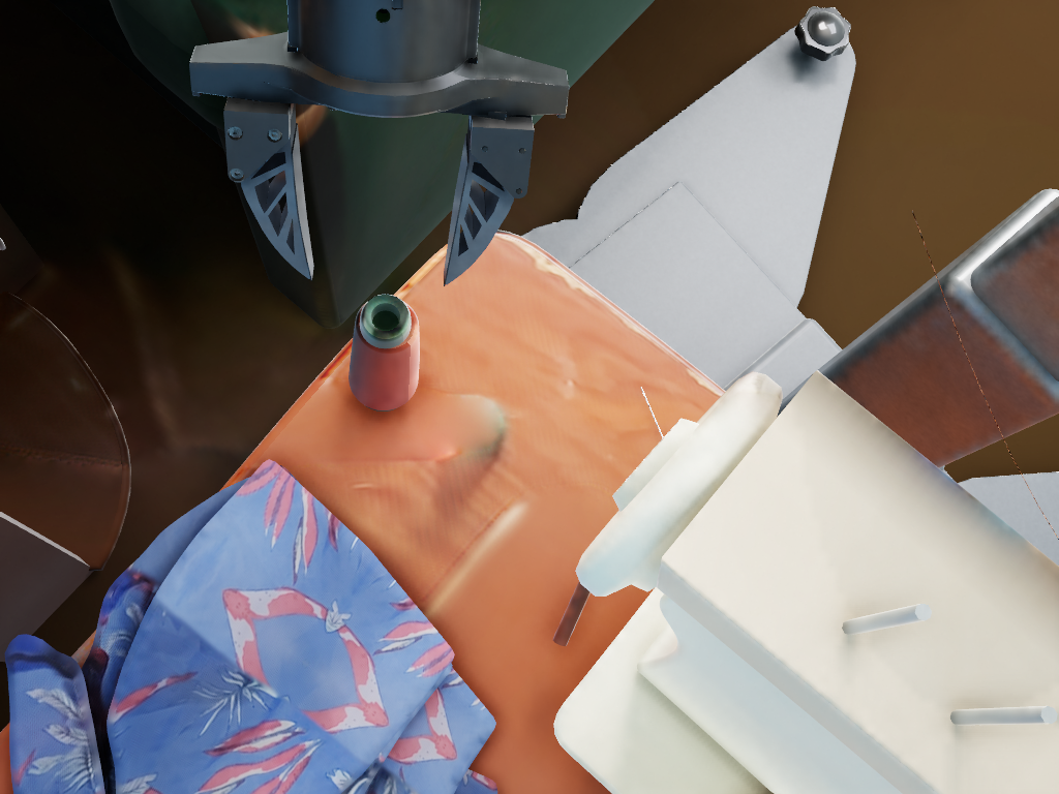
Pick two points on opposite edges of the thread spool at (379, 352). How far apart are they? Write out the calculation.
Physical span: about 3.2 cm
Endpoints: (351, 351), (419, 355)
Span in the image = sqrt((419 - 351)^2 + (355 - 351)^2) = 68 px
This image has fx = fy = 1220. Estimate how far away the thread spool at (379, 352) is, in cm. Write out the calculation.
Distance from the camera = focal length * physical span / span in the image = 1220 * 3.2 / 68 = 57.4 cm
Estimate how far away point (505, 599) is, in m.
0.637
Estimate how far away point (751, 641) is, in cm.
38.9
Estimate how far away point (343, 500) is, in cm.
64.1
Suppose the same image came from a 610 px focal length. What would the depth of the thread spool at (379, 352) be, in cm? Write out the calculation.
Distance from the camera = focal length * physical span / span in the image = 610 * 3.2 / 68 = 28.7 cm
